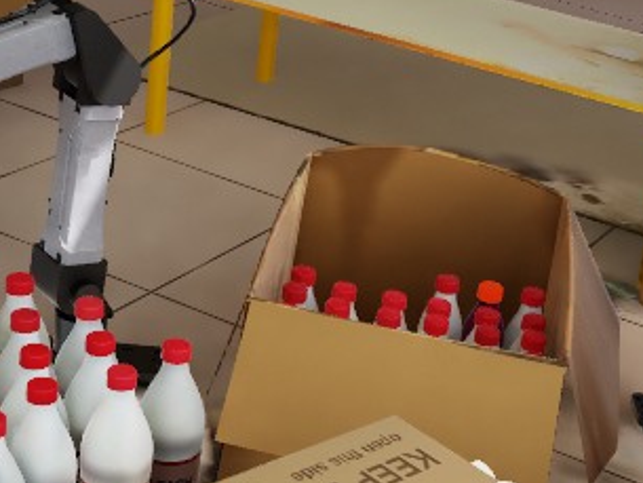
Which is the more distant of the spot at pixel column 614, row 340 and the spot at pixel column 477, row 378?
the spot at pixel column 614, row 340
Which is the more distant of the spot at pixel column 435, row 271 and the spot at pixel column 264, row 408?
the spot at pixel column 435, row 271
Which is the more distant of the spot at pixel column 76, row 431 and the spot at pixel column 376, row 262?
the spot at pixel column 376, row 262
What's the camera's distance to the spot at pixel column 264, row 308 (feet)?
approx. 5.1 ft
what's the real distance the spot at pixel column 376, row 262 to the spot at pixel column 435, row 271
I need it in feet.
approx. 0.3 ft
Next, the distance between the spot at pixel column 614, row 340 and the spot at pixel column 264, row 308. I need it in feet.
approx. 1.7 ft
